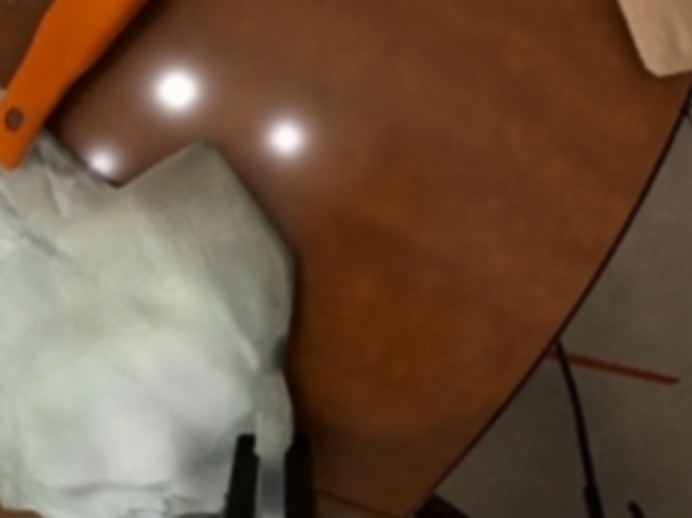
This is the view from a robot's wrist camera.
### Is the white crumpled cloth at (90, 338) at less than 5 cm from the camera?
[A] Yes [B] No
[B] No

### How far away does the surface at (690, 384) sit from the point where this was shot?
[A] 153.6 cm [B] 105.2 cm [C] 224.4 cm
[B] 105.2 cm

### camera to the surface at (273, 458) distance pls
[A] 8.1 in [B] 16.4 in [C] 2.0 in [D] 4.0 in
[D] 4.0 in

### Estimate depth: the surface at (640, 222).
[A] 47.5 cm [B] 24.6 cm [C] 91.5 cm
[C] 91.5 cm

